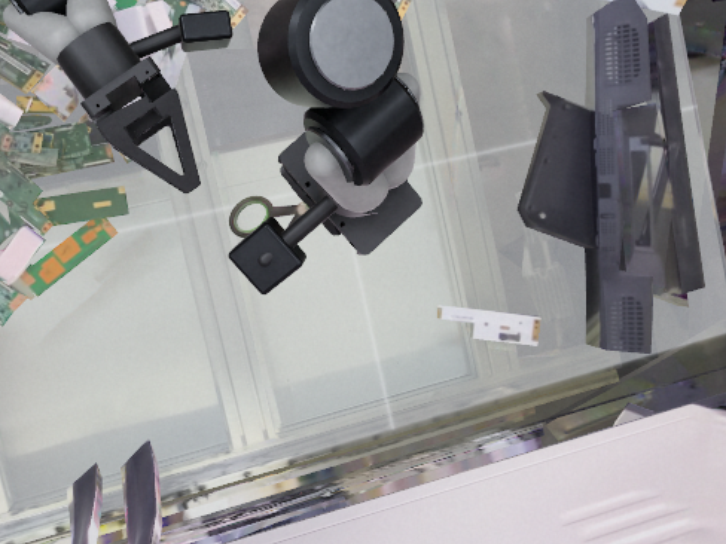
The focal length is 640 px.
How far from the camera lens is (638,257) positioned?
0.931 metres

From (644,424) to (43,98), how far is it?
0.736 m

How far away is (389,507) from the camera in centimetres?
55.3

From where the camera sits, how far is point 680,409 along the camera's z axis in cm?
65.7

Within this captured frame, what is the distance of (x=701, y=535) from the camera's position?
1.446 feet

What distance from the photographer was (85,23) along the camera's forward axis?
48.8 centimetres

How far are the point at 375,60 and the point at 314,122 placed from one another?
0.062 meters

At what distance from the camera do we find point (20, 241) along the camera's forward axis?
2.384 ft

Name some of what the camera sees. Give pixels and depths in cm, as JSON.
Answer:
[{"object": "dark grey housing", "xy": [643, 216], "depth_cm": 92.9}]

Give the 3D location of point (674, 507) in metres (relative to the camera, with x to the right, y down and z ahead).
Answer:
(0.218, 0.166, 0.480)

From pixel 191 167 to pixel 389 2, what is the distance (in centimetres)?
25.0

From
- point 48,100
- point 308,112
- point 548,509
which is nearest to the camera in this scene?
point 308,112

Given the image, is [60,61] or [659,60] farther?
[659,60]

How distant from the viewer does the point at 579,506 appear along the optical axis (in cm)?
50.4

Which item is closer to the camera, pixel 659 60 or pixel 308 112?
pixel 308 112

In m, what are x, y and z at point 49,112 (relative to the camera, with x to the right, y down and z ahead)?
(-0.374, -0.191, 0.735)

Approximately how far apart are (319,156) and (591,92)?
66.1 centimetres

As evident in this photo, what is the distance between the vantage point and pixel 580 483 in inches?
21.22
